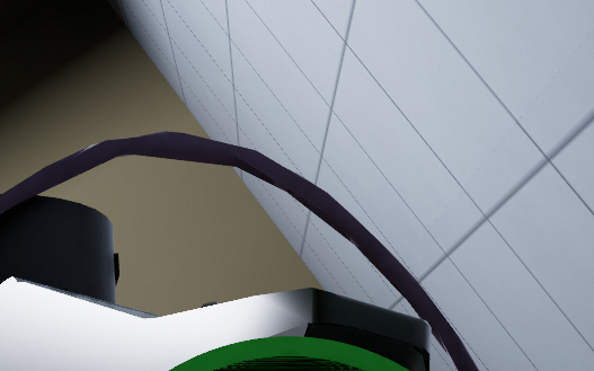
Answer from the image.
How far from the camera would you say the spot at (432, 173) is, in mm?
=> ~1542 millimetres
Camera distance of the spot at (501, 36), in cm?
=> ~104.5 centimetres
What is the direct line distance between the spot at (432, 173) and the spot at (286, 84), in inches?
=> ~21.2 inches
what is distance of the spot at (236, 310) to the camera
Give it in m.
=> ~0.088 metres
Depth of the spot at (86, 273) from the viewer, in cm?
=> ~24.5 centimetres
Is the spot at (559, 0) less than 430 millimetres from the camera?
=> no
